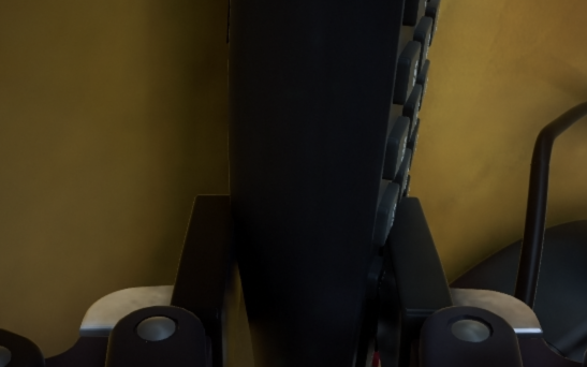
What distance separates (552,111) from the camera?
0.213 m

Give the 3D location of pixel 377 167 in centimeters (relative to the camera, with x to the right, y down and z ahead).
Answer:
(1.1, -0.2, 11.4)

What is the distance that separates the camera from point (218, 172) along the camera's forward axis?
0.560 ft

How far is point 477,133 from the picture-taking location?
0.666 feet

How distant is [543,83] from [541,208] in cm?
5.2

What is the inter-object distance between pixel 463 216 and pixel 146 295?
0.117 meters

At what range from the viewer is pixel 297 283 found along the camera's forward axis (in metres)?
0.126

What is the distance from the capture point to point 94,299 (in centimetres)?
17.1

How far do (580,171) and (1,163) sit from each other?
15.3cm

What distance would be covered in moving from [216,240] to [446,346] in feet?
0.139

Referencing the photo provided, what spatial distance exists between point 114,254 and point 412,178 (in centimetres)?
7.3

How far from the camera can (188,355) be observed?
0.098 metres

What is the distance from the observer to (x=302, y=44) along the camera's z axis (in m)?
0.110

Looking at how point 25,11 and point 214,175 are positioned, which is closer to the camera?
point 25,11

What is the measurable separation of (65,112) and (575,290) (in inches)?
5.00

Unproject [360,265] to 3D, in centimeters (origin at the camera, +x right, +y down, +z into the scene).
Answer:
(1.0, 1.2, 12.1)

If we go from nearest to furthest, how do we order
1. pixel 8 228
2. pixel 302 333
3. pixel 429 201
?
pixel 302 333, pixel 8 228, pixel 429 201

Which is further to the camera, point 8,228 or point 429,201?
point 429,201

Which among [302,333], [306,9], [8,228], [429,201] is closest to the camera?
[306,9]

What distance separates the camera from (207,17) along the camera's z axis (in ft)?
0.501

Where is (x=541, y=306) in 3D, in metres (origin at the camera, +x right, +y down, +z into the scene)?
(0.059, 0.029, 0.203)

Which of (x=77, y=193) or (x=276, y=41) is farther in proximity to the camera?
(x=77, y=193)

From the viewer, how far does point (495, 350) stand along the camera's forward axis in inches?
3.89
